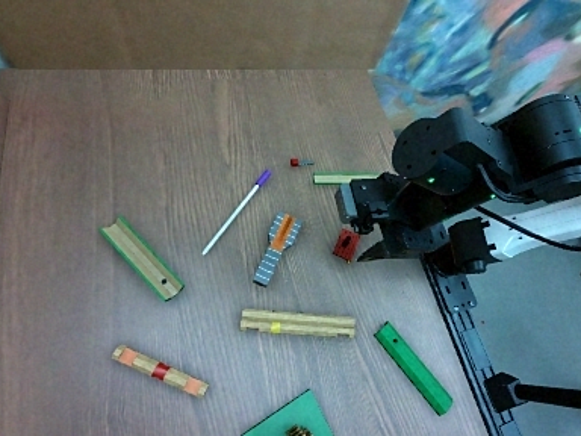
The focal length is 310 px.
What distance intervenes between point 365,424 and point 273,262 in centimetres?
30.6

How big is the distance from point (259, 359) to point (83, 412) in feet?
0.802

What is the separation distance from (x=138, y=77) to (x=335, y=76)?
0.465m

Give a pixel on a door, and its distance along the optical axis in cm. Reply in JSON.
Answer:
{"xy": [348, 246], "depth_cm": 61.0}

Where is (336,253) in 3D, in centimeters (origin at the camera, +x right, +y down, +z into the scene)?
(9.3, 7.0, 60.0)

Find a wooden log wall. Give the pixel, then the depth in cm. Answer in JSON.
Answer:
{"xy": [303, 321], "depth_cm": 52.8}

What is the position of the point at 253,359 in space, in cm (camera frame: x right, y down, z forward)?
(-5.8, 23.1, 51.2)

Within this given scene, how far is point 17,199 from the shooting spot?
1.851ft

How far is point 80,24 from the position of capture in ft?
1.997

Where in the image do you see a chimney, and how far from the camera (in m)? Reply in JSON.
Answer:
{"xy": [285, 229], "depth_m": 0.595}

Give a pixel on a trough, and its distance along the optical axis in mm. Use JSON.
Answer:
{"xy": [142, 253], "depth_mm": 547}

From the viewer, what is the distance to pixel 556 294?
1513mm

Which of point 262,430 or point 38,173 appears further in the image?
point 38,173

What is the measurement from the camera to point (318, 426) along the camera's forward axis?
1.563 feet

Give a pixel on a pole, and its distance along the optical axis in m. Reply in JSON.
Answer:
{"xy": [265, 174], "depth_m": 0.639}

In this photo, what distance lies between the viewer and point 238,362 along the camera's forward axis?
507 mm

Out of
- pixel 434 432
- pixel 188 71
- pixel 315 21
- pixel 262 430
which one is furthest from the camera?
pixel 188 71

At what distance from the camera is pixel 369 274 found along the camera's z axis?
60.0 cm

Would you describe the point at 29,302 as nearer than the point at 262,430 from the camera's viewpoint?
No

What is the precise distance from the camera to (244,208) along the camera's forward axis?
61.8 centimetres

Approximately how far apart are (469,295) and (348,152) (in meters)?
0.403

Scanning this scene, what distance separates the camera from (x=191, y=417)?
47.1 cm
